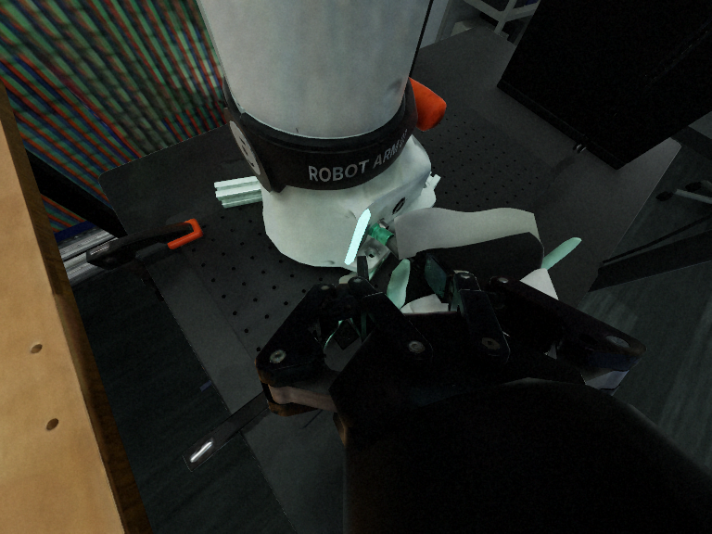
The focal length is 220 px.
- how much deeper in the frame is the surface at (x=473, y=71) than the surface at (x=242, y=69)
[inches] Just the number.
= 18.6
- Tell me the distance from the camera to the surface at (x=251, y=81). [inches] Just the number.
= 4.0
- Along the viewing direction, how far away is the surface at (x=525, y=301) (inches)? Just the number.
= 4.1
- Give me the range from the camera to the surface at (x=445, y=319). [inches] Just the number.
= 3.7
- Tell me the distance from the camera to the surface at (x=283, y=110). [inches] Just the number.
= 4.2
